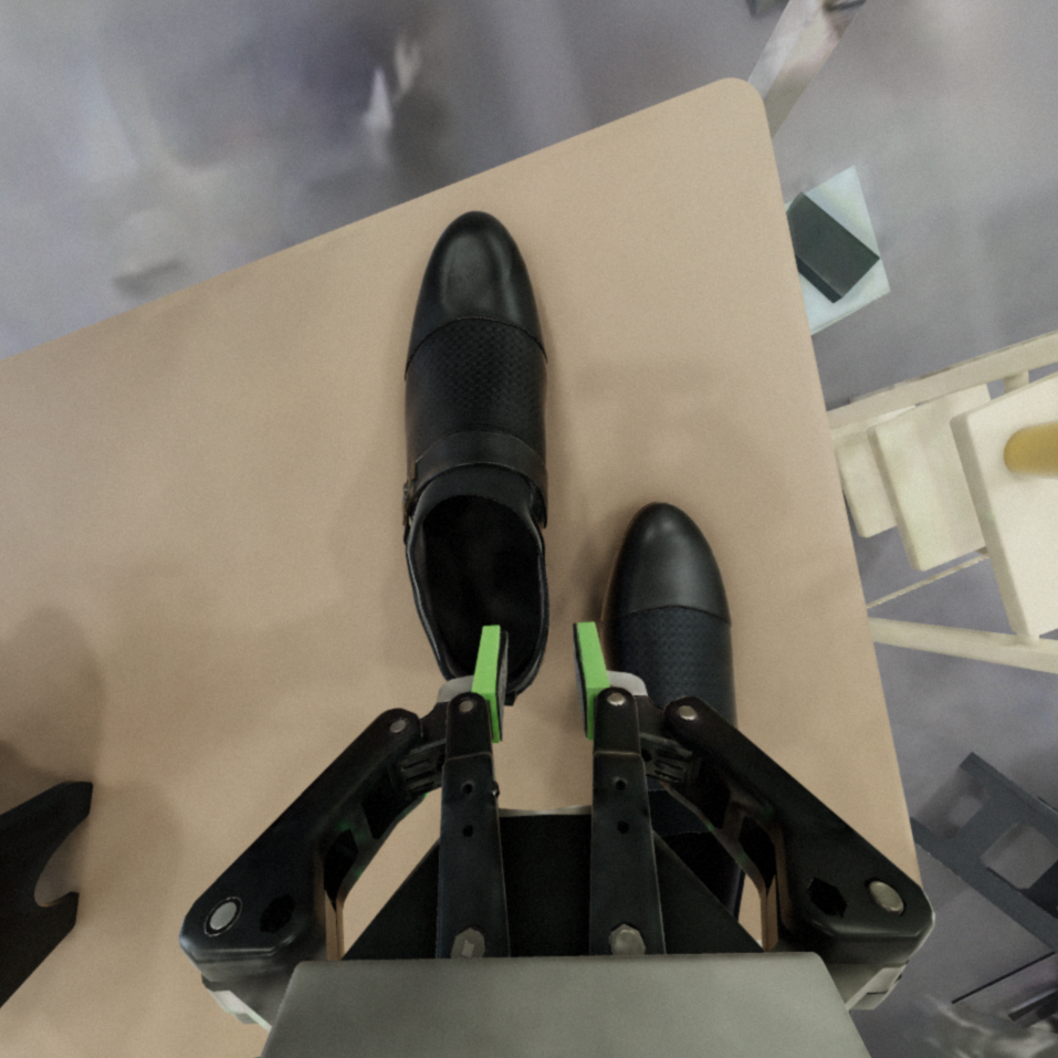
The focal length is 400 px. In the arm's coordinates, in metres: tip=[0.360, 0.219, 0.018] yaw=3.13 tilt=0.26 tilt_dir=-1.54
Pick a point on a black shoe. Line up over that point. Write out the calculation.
Black shoe: at (452, 551)
Going straight down, the gripper lands at: (540, 590)
Gap right in the image ~ -0.054 m
Gap up in the image ~ 0.026 m
Image right, in the arm's axes = (cos(yaw), sin(yaw)) = (cos(3.13), sin(3.13)) = (-1.000, 0.012)
Image up, in the arm's axes = (-sin(yaw), cos(yaw)) = (-0.012, -1.000)
Move = gap right * image right + gap up * image up = -0.054 * (-1.000, 0.012) + 0.026 * (-0.012, -1.000) = (0.054, -0.027) m
Target = tip + move = (0.360, 0.219) + (0.054, -0.027) = (0.414, 0.192) m
Distance to move = sqrt(0.054**2 + (-0.027)**2) = 0.060 m
Lined up to begin with (within 0.02 m)? 0.060 >= 0.02, so no
